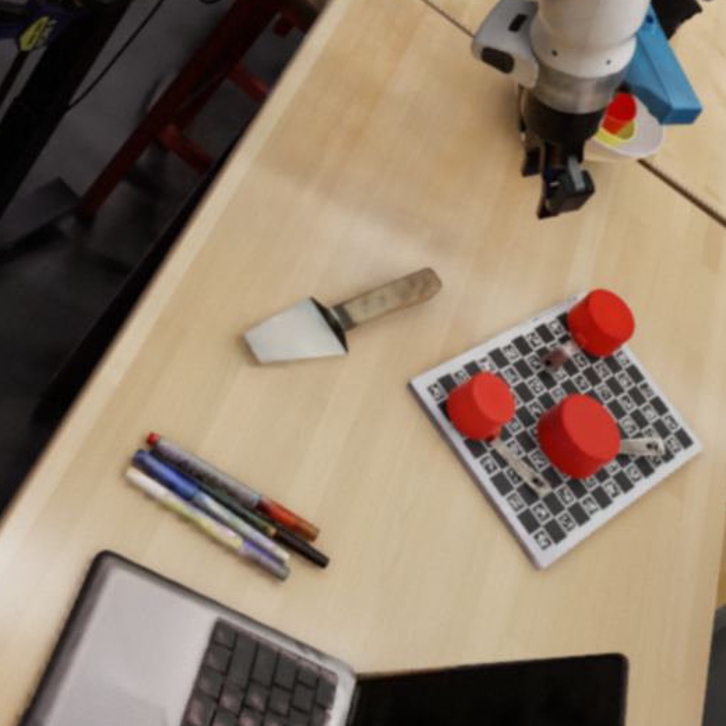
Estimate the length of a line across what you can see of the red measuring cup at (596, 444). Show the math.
Actual size ≈ 6.8 cm
Endpoints: (576, 478), (612, 417)
Size in pixels = √((612 − 576)² + (478 − 417)²) = 71 px
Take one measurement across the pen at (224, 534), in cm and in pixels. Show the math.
Actual size ≈ 14.5 cm
Endpoints: (125, 469), (287, 576)
Size in pixels = √((287 − 125)² + (576 − 469)²) = 194 px
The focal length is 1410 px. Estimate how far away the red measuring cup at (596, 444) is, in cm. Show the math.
Depth = focal length × actual size ÷ size in pixels = 1410 × 6.8 ÷ 71 = 135.0 cm
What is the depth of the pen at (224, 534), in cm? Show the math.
Depth = focal length × actual size ÷ size in pixels = 1410 × 14.5 ÷ 194 = 105.4 cm
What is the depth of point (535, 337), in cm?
137.9
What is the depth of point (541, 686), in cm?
96.2
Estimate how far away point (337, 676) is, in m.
1.025
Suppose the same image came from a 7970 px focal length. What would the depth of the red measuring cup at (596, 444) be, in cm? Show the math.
Depth = focal length × actual size ÷ size in pixels = 7970 × 6.8 ÷ 71 = 763.3 cm
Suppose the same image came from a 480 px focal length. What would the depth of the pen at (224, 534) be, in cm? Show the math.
Depth = focal length × actual size ÷ size in pixels = 480 × 14.5 ÷ 194 = 35.9 cm
